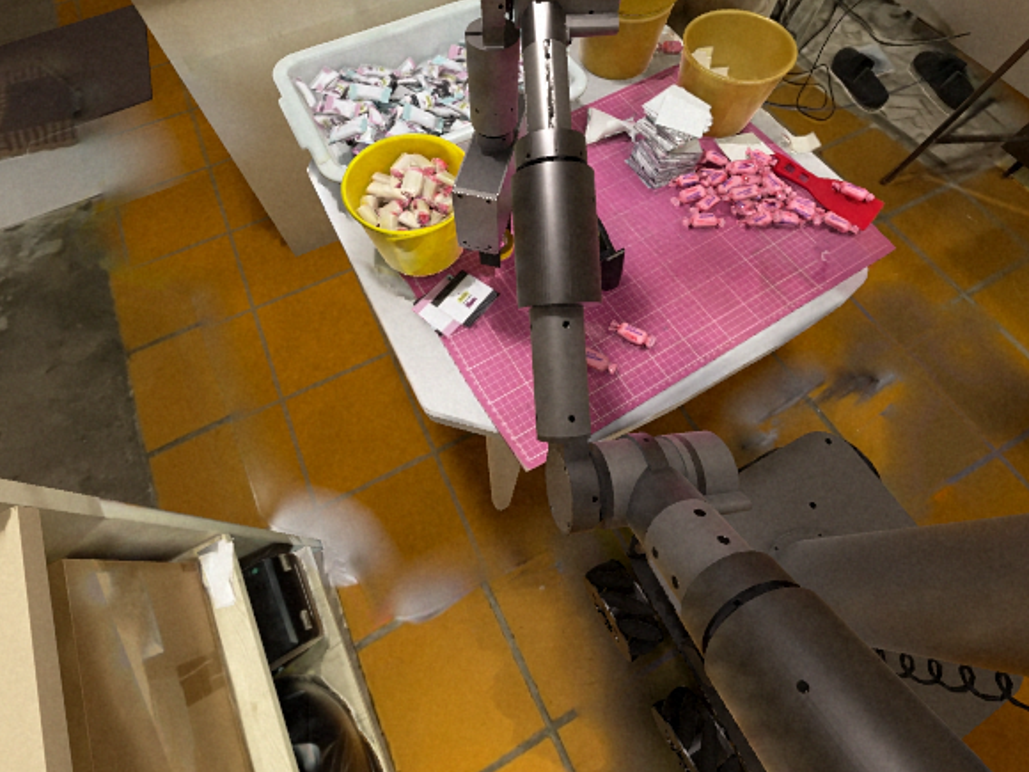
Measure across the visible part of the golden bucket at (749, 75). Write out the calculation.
Real size ≈ 15.2 cm
Edges: (683, 33), (765, 99)
Apparent size = √((765 − 683)² + (99 − 33)²) = 105 px
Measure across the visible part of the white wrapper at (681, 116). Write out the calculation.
Real size ≈ 6.8 cm
Edges: (660, 108), (706, 126)
Apparent size = √((706 − 660)² + (126 − 108)²) = 49 px
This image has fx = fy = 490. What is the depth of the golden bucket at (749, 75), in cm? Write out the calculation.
Distance from the camera = focal length × real size / apparent size = 490 × 15.2 / 105 = 70.9 cm
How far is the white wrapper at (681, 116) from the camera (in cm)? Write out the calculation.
Distance from the camera = focal length × real size / apparent size = 490 × 6.8 / 49 = 68.0 cm
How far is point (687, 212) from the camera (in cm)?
70.4
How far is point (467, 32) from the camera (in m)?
0.379
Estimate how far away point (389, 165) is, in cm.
63.6
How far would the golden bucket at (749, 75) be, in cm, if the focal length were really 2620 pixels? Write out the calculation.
Distance from the camera = focal length × real size / apparent size = 2620 × 15.2 / 105 = 379.3 cm
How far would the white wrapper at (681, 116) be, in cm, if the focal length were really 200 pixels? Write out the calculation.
Distance from the camera = focal length × real size / apparent size = 200 × 6.8 / 49 = 27.8 cm
